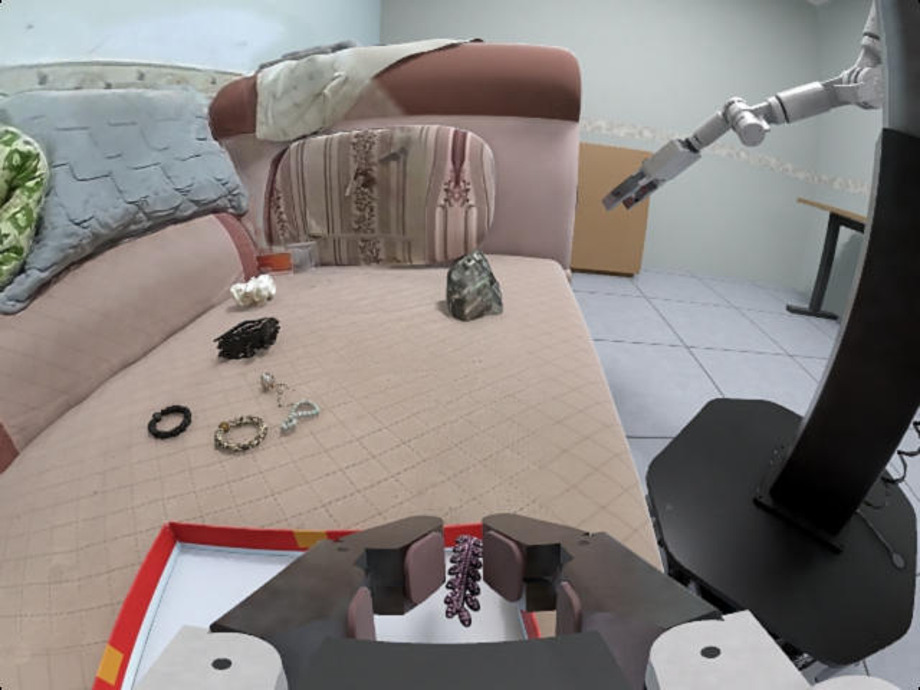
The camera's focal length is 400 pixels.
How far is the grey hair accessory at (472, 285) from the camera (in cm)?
72.9
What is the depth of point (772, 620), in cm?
26.8
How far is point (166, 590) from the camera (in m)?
0.194
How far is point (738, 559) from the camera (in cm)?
35.5
